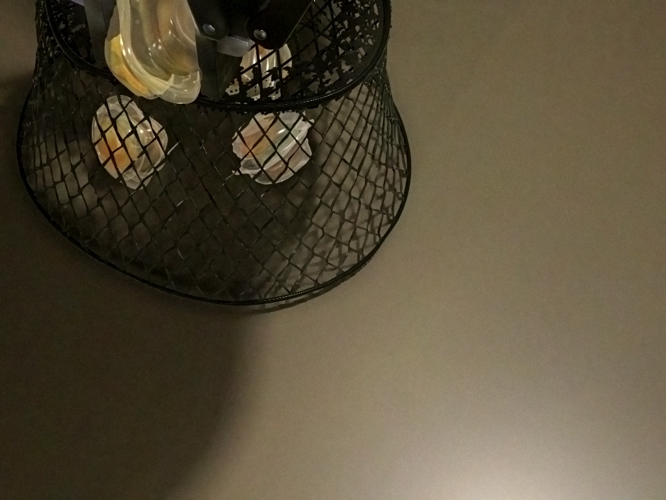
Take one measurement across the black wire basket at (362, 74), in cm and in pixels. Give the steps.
True span: about 19.1 cm
Edge pixels: (16, 152), (410, 152)
Span in pixels = 410 - 16 = 394 px
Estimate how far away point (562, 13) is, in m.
0.74
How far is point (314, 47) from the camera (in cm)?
72.2
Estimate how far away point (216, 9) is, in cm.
44.0
